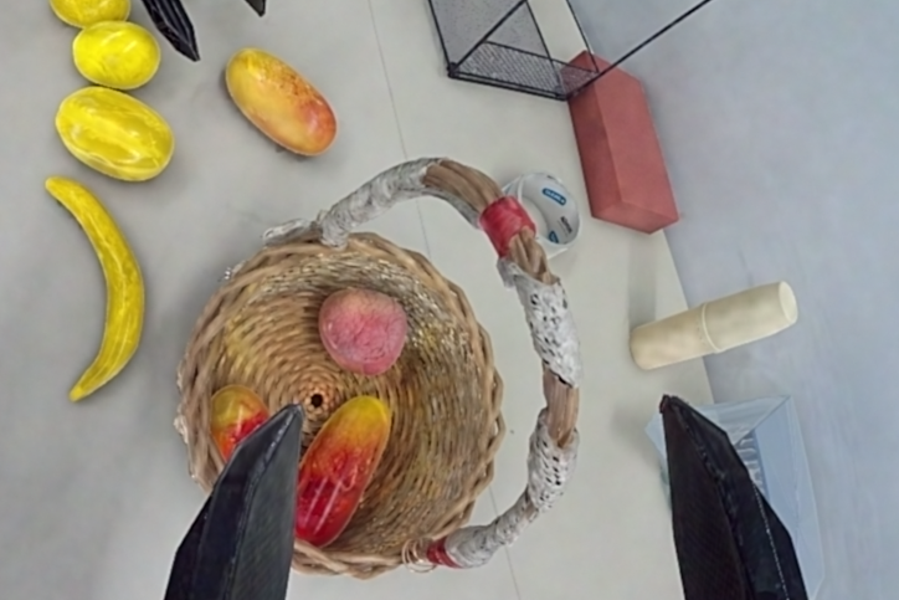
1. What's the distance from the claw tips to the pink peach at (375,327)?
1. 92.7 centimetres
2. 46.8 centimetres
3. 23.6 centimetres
3
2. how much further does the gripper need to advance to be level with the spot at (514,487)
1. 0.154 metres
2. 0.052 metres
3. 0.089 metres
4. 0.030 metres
1
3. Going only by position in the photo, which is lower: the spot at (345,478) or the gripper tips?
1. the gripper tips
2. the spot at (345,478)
2
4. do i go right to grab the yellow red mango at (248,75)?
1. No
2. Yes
1
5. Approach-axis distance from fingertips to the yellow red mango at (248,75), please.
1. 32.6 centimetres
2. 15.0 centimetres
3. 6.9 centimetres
1
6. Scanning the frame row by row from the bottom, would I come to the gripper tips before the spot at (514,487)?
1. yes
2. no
2
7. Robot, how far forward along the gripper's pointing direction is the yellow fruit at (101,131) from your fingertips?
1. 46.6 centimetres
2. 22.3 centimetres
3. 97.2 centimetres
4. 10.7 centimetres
2
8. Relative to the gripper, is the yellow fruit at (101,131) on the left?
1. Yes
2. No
1
